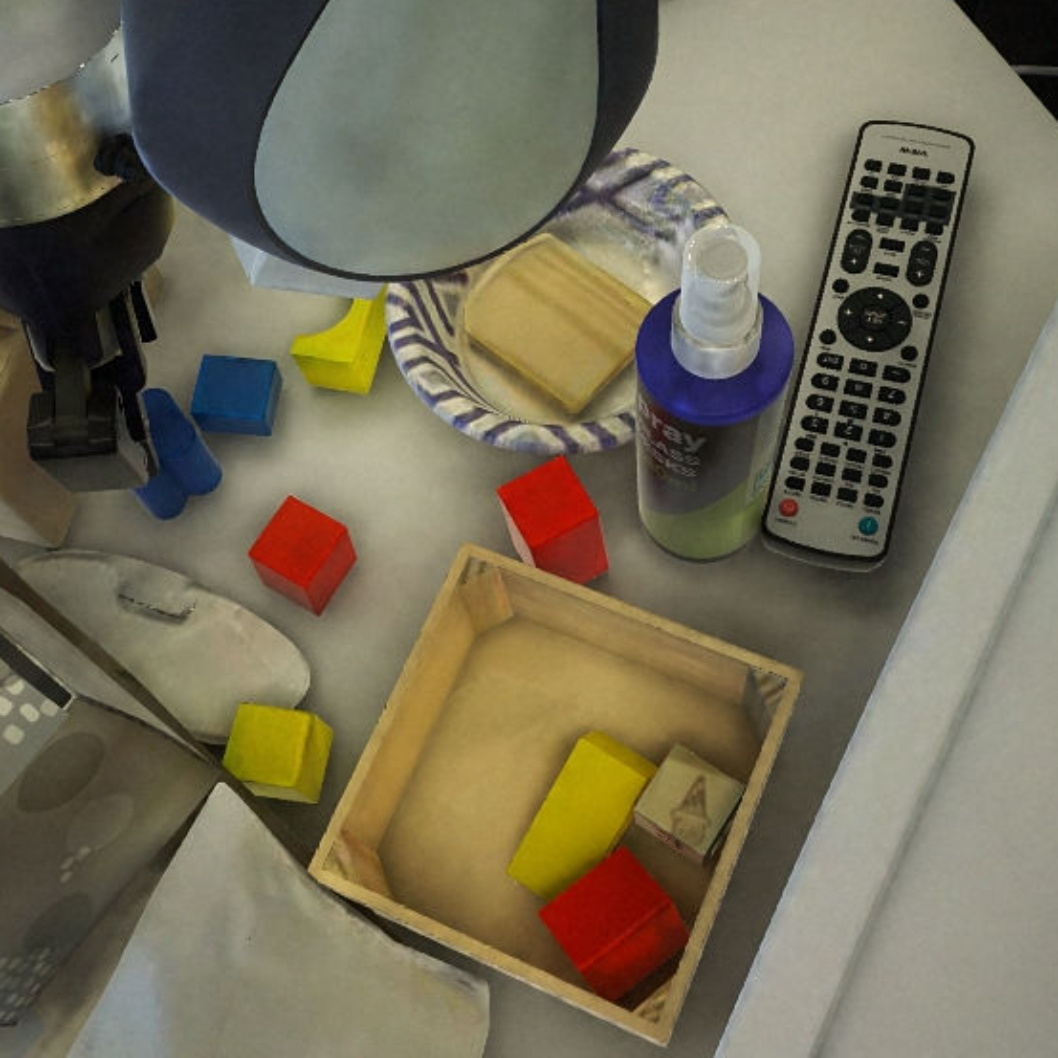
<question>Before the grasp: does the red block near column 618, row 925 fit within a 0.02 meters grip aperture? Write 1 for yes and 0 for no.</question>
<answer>0</answer>
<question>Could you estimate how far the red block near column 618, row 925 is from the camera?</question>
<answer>0.476 meters</answer>
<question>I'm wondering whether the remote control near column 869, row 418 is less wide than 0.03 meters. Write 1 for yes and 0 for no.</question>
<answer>0</answer>
